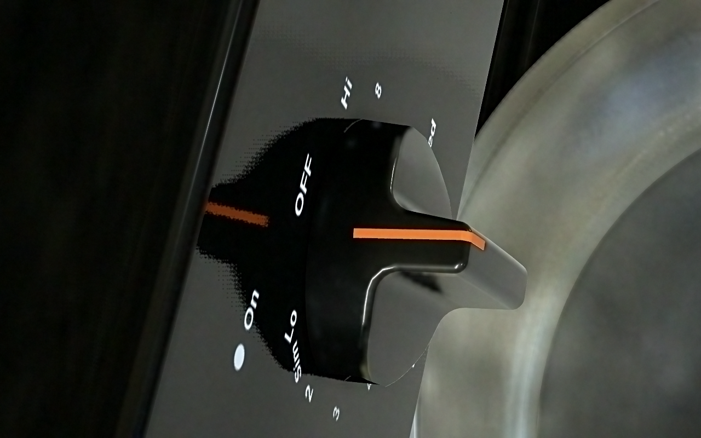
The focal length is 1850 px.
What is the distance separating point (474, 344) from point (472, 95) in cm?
13.0

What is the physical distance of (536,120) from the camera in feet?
1.76

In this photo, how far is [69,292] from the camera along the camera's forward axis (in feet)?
0.91

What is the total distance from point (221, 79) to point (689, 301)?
11.59 inches

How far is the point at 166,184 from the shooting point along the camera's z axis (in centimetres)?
28.1

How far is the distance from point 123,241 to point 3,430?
0.03m

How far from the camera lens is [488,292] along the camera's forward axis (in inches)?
13.47

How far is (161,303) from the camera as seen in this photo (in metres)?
0.28

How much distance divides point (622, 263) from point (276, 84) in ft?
0.89

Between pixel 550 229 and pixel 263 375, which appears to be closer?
pixel 263 375

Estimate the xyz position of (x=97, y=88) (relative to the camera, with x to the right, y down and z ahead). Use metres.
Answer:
(-0.040, -0.020, 0.289)

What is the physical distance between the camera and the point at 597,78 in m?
0.55

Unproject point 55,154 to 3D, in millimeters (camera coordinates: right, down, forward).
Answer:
(-46, -10, 287)

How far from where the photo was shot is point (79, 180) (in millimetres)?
284

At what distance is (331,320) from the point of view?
1.082 feet

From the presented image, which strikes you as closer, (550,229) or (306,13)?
(306,13)

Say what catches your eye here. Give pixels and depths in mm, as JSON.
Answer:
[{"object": "stove knob", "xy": [399, 219], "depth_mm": 324}]

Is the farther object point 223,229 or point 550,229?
point 550,229
